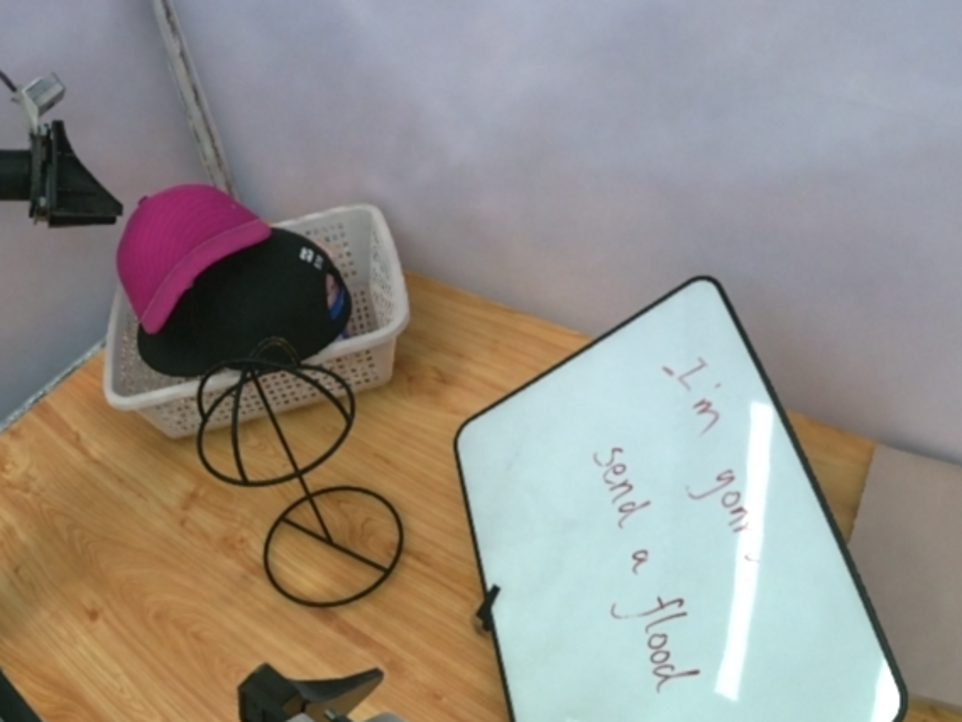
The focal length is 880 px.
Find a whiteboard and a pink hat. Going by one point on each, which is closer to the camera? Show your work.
Whiteboard: at (629, 541), depth ≈ 67.4 cm
Pink hat: at (181, 225), depth ≈ 89.8 cm
Compare the depths: 67.4 < 89.8
Closer: whiteboard
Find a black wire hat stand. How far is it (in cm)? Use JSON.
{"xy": [249, 367], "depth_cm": 70.0}
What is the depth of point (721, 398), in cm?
68.5
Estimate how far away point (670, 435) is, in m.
0.699
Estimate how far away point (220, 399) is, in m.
0.778
